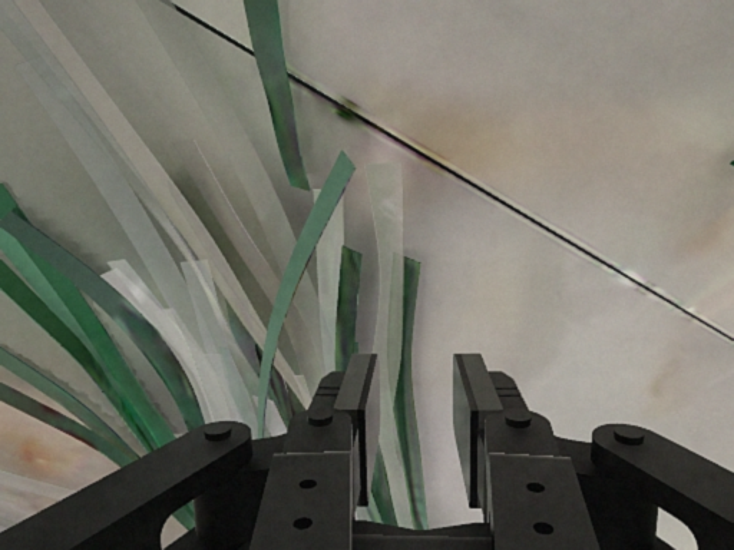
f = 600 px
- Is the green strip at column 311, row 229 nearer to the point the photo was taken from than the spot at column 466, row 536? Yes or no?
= no
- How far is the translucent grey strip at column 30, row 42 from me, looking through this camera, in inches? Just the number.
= 6.0
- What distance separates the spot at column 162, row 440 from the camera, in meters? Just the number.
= 0.295
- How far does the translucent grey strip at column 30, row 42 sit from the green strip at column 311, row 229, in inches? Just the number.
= 3.5
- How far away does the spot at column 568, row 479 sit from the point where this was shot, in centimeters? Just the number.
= 8.4
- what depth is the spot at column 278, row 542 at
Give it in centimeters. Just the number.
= 7.2
